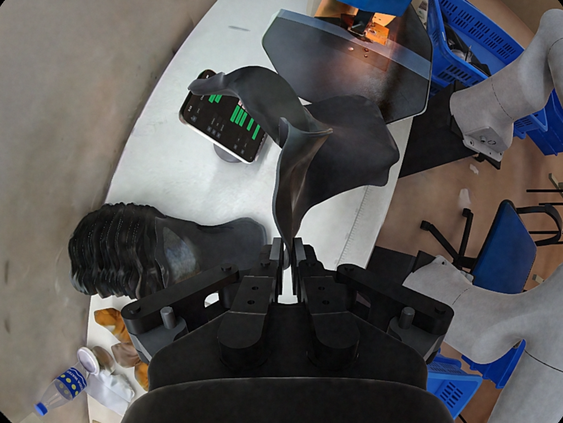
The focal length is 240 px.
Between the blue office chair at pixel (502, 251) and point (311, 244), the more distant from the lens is the blue office chair at pixel (502, 251).
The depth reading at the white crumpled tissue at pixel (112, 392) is 15.0 in.
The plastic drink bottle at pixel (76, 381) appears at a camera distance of 12.4 in.
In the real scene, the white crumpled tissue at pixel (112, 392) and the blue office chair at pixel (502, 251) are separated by 53.9 in, point to point.
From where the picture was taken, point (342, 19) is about 10.1 in away.
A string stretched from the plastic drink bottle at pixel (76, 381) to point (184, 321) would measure 24.4 in.
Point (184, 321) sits 3.2 in from the camera.
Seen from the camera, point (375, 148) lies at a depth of 8.0 in.
